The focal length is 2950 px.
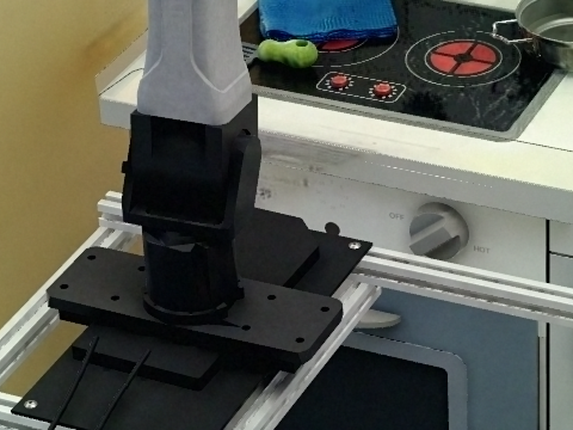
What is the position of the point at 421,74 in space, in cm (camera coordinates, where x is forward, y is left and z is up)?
(230.7, -10.6, 11.0)

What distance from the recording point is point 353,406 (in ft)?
7.763

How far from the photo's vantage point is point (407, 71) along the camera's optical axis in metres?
2.313

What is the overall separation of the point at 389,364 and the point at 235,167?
0.419 metres

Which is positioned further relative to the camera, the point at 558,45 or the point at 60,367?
the point at 558,45

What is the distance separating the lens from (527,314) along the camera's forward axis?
2.063 meters

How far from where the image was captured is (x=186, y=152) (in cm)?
195.1

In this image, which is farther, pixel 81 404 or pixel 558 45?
pixel 558 45

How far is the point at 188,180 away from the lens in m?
1.957

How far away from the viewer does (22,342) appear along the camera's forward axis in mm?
2076

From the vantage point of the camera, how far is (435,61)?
2.324m

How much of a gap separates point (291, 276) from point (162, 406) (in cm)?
16.2

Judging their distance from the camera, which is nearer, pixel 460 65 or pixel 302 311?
pixel 302 311

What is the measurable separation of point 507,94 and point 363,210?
14.3 cm

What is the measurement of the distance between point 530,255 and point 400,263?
15.6cm

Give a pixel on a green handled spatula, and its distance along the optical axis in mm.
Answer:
(290,49), 2312 mm

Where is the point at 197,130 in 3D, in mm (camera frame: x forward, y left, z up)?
(1953, 59, 56)

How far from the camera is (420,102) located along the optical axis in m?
2.270

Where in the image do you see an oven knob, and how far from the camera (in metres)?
[441,222], 2.218 metres
